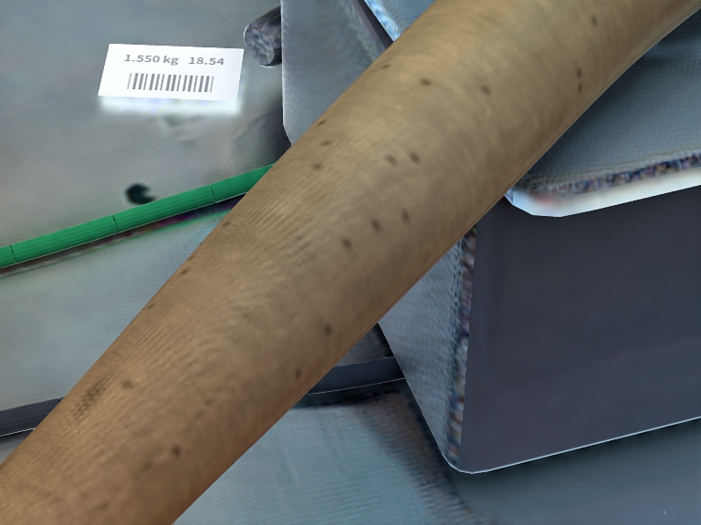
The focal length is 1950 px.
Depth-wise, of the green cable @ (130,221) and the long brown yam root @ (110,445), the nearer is the long brown yam root.
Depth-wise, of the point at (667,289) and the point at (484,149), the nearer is the point at (484,149).
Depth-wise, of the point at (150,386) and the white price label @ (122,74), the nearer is the point at (150,386).
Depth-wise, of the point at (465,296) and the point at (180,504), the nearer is the point at (180,504).
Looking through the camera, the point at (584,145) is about 21 in away.
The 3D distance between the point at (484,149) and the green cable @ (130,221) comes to 10 in.
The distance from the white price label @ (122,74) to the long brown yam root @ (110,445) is 15 in.
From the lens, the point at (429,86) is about 19 in away.
